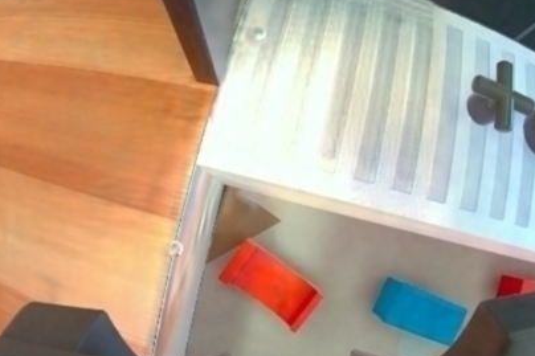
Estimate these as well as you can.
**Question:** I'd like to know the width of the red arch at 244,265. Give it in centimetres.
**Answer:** 3.1 centimeters

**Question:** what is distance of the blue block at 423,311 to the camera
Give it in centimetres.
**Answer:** 20.5 centimeters

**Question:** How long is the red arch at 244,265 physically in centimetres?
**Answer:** 5.8 centimeters

